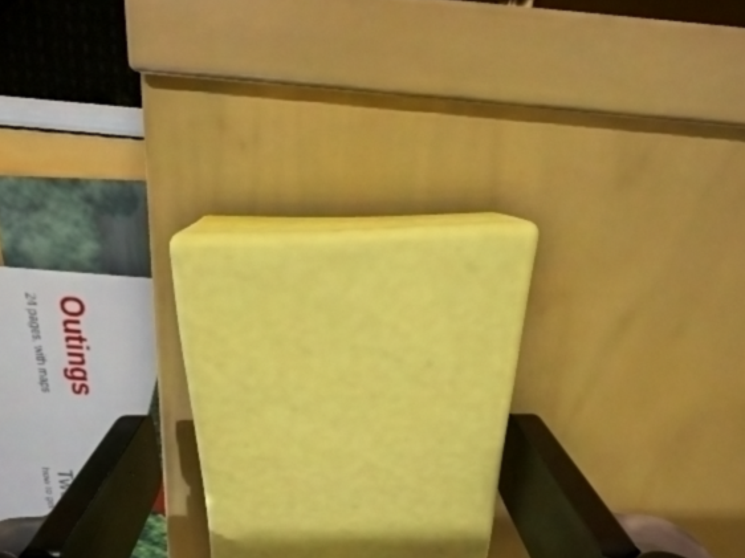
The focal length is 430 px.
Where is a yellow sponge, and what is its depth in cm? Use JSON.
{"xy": [353, 396], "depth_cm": 8.8}
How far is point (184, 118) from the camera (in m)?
0.093
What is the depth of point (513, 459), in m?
0.096
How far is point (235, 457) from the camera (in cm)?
9.3
